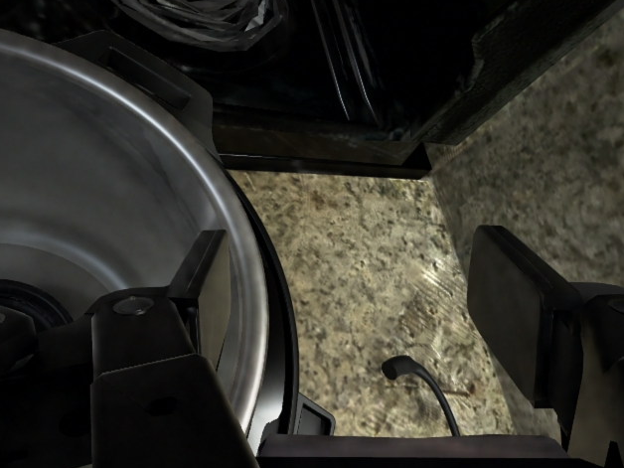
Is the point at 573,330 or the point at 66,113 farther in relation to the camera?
the point at 66,113

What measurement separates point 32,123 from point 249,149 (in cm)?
25.0

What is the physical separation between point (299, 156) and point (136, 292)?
0.398 metres

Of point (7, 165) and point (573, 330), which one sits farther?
point (7, 165)

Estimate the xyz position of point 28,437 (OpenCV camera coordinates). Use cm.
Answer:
(-3.7, 2.6, 6.2)

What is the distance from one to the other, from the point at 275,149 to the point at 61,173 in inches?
9.51

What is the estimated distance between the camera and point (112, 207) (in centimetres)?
24.3

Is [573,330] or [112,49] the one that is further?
[112,49]

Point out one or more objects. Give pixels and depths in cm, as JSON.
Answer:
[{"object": "black power cord", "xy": [406, 366], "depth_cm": 40.3}]

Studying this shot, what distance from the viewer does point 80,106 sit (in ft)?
0.620

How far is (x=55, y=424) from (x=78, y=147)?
176mm

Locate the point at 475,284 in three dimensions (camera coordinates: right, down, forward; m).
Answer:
(0.038, 0.012, 0.112)

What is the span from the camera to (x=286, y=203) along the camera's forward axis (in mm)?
465

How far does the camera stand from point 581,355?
7.0cm

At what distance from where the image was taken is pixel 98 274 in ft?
0.920

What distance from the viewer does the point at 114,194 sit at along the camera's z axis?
9.15 inches

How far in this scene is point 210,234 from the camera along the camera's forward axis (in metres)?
0.107

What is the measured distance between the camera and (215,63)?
46.1cm
